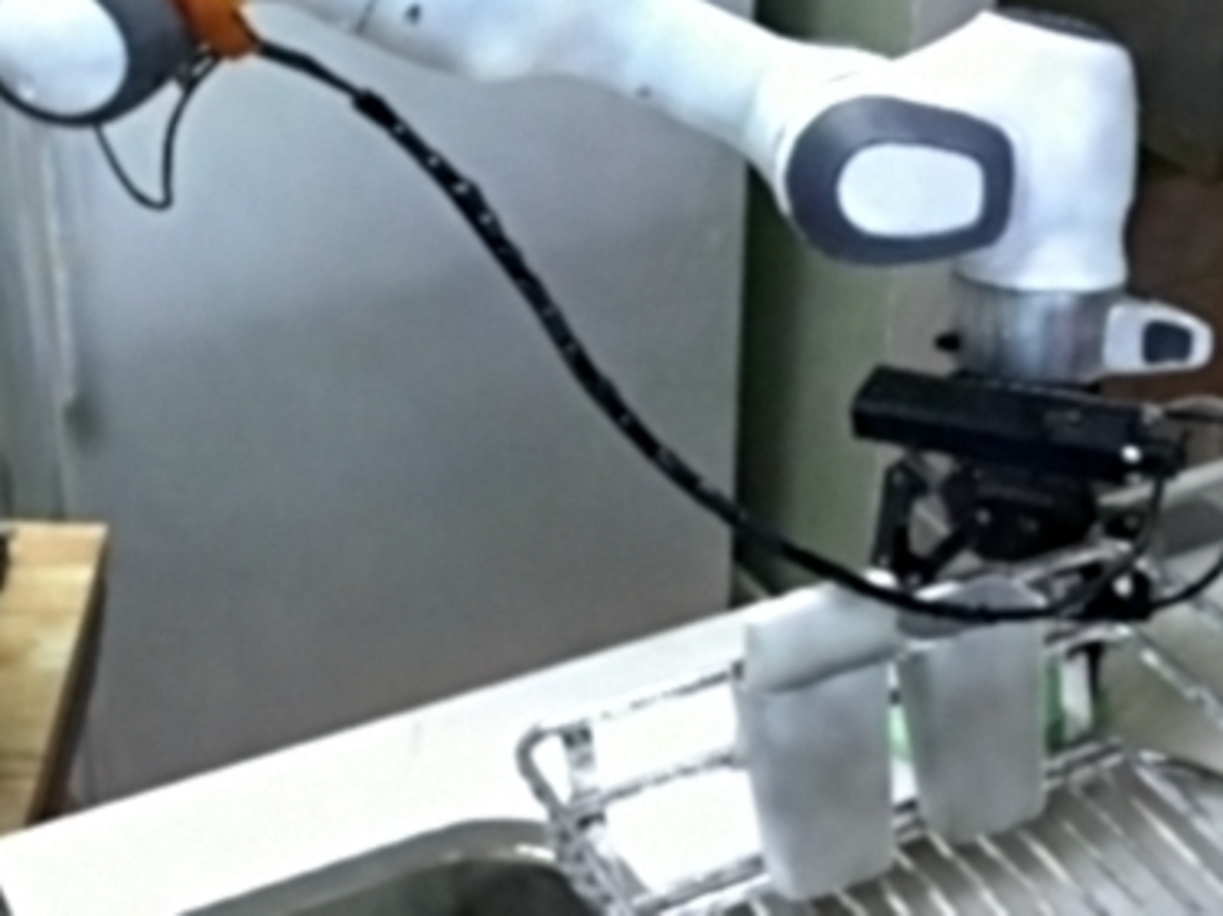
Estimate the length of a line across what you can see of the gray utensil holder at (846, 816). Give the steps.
Physical span ≈ 14.9 cm
Edges: (750, 786), (1043, 696)
Span in the image = √((1043 − 750)² + (786 − 696)²) = 307 px
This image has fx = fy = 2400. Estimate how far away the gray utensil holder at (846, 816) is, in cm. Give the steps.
Depth = focal length × physical span / span in the image = 2400 × 14.9 / 307 = 116.5 cm
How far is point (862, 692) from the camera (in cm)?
110.2
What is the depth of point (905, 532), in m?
1.291
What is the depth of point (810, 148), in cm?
116.1
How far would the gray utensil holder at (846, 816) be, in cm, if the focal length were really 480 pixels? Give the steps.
Depth = focal length × physical span / span in the image = 480 × 14.9 / 307 = 23.3 cm
